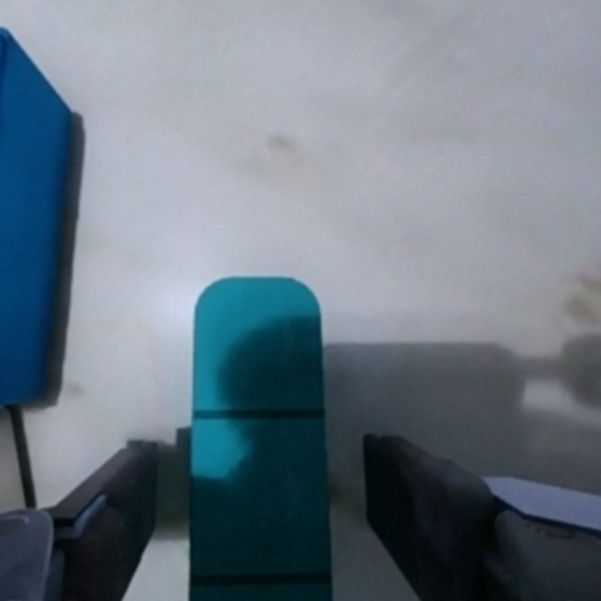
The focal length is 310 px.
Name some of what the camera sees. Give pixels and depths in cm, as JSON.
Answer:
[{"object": "long teal building block", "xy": [237, 476], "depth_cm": 6.3}]

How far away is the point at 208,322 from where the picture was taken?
66 millimetres

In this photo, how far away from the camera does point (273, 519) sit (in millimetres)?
64

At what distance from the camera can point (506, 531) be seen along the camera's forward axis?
0.051m

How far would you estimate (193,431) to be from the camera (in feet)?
0.204

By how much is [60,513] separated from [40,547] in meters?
0.014

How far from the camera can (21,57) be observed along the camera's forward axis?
3.45 inches

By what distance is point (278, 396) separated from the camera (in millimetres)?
67

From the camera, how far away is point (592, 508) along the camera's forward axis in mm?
58

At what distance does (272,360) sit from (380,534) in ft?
0.177

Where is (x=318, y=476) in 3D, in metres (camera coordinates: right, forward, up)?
(0.000, 0.067, -0.037)

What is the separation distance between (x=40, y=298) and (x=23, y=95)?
73 millimetres

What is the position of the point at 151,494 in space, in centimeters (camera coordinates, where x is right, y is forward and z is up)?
(-4.3, 7.5, -5.2)

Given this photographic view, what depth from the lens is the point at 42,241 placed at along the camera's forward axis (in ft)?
0.326
